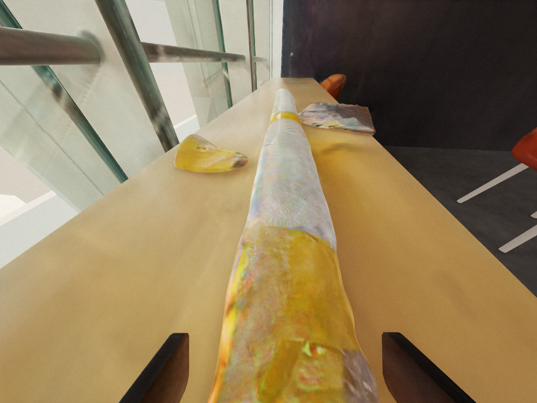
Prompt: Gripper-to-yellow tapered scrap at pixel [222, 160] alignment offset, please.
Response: Left 8cm, then up 14cm.

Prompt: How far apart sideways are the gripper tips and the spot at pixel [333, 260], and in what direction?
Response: Right 3cm.

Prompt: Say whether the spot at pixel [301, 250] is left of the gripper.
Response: No.

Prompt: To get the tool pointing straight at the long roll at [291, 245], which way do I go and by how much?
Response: Right 1cm, then up 4cm.

